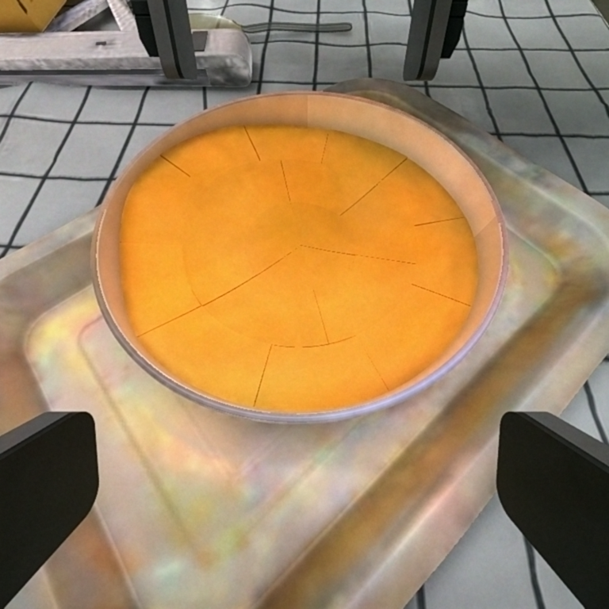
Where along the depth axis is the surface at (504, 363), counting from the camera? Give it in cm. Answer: The surface at (504, 363) sits about 12.3 cm away.
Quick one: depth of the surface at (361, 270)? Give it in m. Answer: It's about 0.095 m away.
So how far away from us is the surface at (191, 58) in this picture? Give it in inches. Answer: 4.7 in from the camera.
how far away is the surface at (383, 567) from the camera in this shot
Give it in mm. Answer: The camera is 88 mm from the surface at (383, 567).
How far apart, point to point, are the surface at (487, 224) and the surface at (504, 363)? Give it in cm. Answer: My estimate is 6.4 cm.
